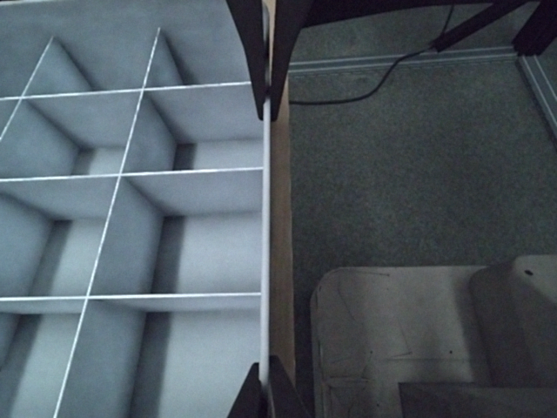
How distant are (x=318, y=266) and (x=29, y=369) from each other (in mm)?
687

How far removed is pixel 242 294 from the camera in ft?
0.388

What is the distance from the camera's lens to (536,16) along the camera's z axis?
96.6cm

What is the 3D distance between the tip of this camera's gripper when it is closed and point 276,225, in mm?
119

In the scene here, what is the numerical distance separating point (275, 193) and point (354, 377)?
40.2 centimetres

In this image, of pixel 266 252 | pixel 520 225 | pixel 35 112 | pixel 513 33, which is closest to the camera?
pixel 266 252

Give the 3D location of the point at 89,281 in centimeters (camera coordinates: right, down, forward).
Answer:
(-11.8, 4.5, 17.9)

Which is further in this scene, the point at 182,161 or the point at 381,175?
the point at 381,175

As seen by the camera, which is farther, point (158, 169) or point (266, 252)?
point (158, 169)

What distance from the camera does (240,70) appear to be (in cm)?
22.8

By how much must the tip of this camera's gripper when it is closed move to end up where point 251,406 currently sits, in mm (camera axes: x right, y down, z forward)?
(-2, -8, -28)

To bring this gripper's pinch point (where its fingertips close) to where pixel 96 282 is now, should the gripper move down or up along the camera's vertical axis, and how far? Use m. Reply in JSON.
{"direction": "up", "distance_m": 0.025}

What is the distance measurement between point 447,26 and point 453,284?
1144 mm

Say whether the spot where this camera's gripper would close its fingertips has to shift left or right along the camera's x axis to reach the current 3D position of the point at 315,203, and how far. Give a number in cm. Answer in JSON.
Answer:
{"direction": "right", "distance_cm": 11.7}

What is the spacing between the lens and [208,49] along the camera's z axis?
214 mm

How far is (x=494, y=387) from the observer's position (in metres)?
0.456

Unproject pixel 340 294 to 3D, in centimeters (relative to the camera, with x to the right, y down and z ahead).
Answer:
(11.4, 15.7, 52.4)

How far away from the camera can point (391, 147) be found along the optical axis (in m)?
0.941

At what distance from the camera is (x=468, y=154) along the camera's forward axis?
917mm

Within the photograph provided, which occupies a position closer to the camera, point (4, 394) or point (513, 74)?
point (4, 394)

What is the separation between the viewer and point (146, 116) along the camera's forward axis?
177 mm

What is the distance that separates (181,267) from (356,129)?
3.007 ft

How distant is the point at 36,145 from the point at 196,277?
0.137 metres

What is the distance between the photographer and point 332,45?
1.149 metres

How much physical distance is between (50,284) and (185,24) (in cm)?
19.3

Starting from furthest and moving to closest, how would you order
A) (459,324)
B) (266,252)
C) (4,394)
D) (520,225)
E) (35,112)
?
(520,225) > (459,324) > (35,112) > (4,394) > (266,252)

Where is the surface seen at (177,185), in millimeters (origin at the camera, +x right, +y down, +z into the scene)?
(-55, -13, 158)
